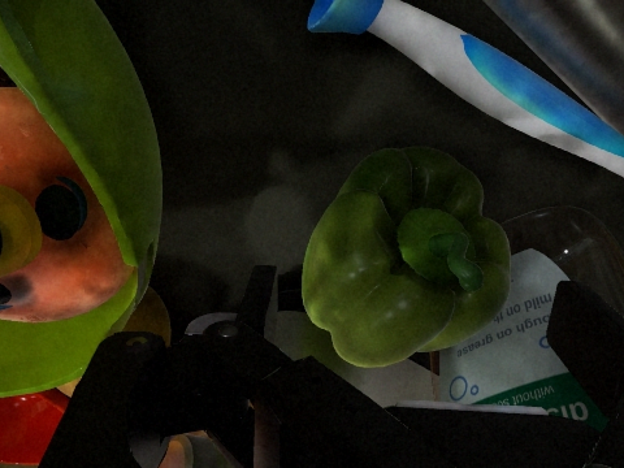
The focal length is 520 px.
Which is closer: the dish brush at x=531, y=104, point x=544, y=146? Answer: the dish brush at x=531, y=104
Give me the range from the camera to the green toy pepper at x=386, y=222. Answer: Roughly 0.184 m.
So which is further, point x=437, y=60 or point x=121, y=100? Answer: That would be point x=437, y=60.
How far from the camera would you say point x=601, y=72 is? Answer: Close to 0.181 m.
